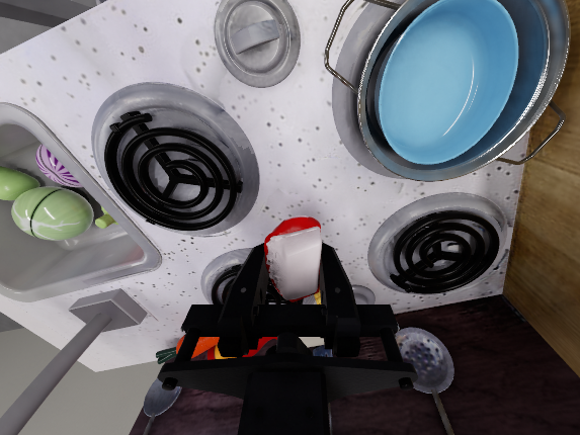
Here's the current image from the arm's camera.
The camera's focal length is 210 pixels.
wrist-cam TCP alignment to the silver hanging utensil seen at (x=166, y=398):
Left 17.1 cm, down 26.2 cm.
wrist-cam TCP alignment to the light blue bowl seen at (x=440, y=90):
Right 9.3 cm, up 9.8 cm.
wrist-cam TCP alignment to the green pear-shaped toy seen at (x=5, y=180):
Left 32.9 cm, up 0.3 cm.
lateral correction for the green cabbage seen at (x=60, y=210):
Left.
forward reach from the fingertips to the green pear-shaped toy seen at (x=5, y=180):
10.9 cm.
end effector advance needed to reach the green cabbage seen at (x=60, y=210):
9.2 cm.
the silver hanging utensil seen at (x=166, y=398) ahead of fingertips along the gripper's axis:
0.7 cm.
the light blue bowl seen at (x=440, y=90) along-axis offset from the gripper tips:
4.1 cm.
